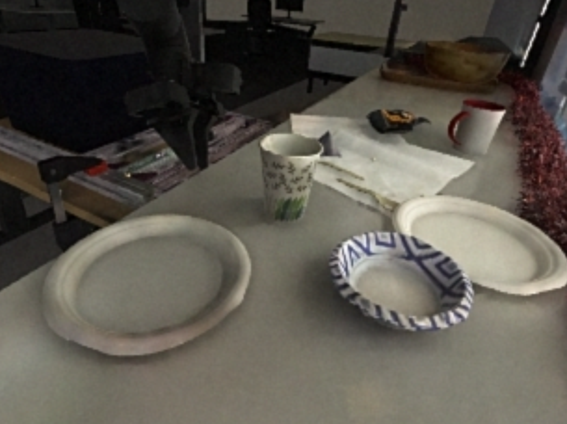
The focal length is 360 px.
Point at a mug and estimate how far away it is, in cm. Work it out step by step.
Position in the image: (476, 125)
Edges: (461, 152), (485, 100)
Size in the image = √((485 − 461)² + (152 − 100)²) = 57 px
True size ≈ 13.6 cm
Depth = focal length × true size ÷ size in the image = 360 × 13.6 ÷ 57 = 85.9 cm
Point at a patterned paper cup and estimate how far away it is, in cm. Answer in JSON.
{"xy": [289, 162], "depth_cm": 47.9}
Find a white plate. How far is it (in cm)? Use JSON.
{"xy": [123, 233], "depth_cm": 48.0}
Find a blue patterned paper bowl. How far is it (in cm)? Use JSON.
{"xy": [443, 287], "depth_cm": 41.4}
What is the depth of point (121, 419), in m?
0.286
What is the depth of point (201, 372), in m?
0.324
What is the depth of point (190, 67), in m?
0.452
